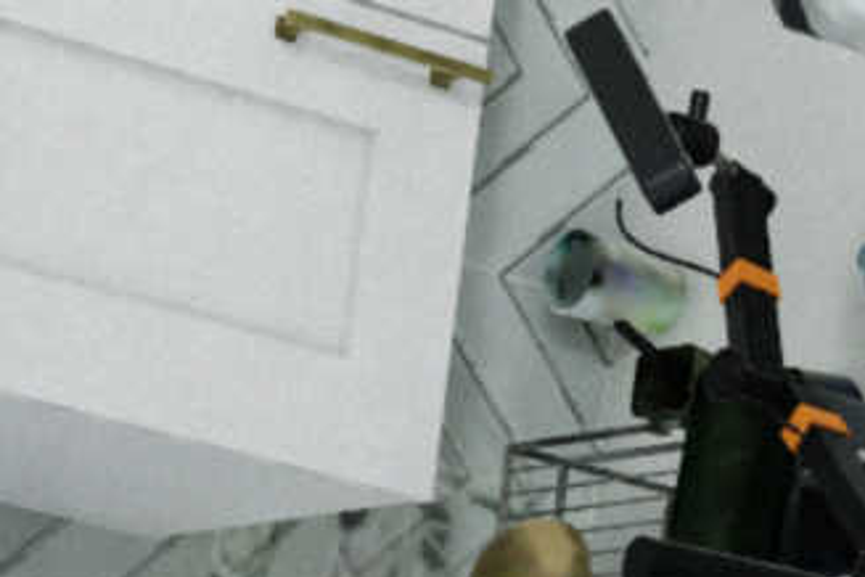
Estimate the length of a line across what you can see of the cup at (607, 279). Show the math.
Real size ≈ 10.2 cm
Edges: (545, 266), (684, 297)
Apparent size = √((684 - 545)² + (297 - 266)²) = 142 px
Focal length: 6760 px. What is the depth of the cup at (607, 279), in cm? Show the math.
Distance from the camera = focal length × real size / apparent size = 6760 × 10.2 / 142 = 485.6 cm
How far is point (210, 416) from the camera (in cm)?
428.6
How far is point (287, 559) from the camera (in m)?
4.707
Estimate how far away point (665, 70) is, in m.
4.927
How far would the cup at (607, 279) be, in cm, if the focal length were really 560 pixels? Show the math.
Distance from the camera = focal length × real size / apparent size = 560 × 10.2 / 142 = 40.2 cm
